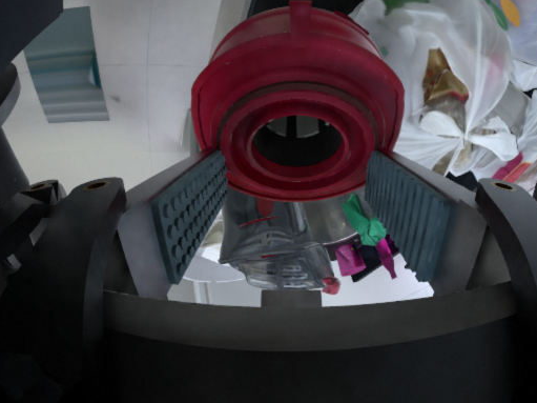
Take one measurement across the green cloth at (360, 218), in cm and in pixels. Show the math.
True span ~ 17.5 cm
Opposite edges: (345, 200), (379, 241)
Apparent span = sqrt((379 - 345)**2 + (241 - 200)**2) = 53 px
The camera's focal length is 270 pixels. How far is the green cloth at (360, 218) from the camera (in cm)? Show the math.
Depth = focal length * true span / apparent span = 270 * 17.5 / 53 = 89.2 cm
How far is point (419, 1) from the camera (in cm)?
16.0
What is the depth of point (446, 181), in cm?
6.3
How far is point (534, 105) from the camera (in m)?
0.32
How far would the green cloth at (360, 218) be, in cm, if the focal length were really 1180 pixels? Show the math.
Depth = focal length * true span / apparent span = 1180 * 17.5 / 53 = 389.6 cm
